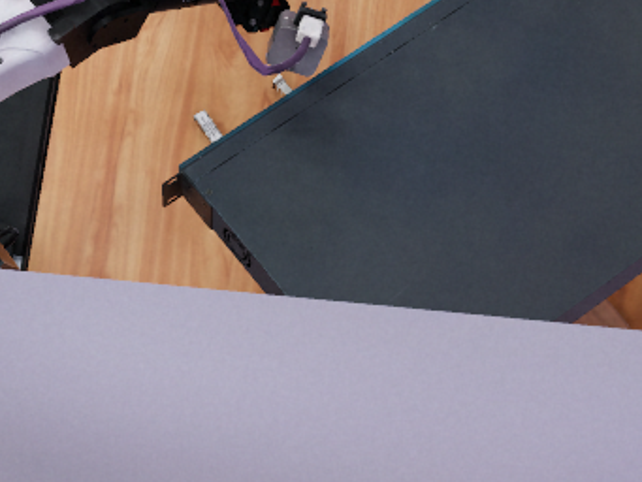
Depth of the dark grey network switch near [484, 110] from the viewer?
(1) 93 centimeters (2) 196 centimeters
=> 2
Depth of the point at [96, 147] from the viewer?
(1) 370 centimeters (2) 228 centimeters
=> 2
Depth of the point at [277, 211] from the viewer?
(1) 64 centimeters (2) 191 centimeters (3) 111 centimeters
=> 2
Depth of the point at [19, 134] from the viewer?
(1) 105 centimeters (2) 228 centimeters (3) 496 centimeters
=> 2
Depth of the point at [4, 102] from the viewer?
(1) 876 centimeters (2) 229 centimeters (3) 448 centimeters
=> 2
